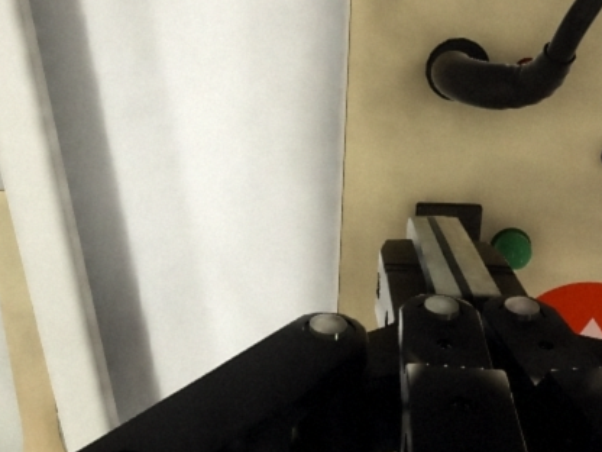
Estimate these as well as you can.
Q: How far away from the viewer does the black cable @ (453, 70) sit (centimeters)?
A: 15.8 cm from the camera.
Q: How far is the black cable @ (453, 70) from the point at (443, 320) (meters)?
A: approx 0.058 m
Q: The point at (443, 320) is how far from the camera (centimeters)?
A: Approximately 12.3 cm.
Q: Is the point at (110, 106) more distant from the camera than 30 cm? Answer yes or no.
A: No
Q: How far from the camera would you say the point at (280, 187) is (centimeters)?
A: It's about 21.6 cm away.
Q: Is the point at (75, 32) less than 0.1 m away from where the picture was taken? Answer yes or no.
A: No
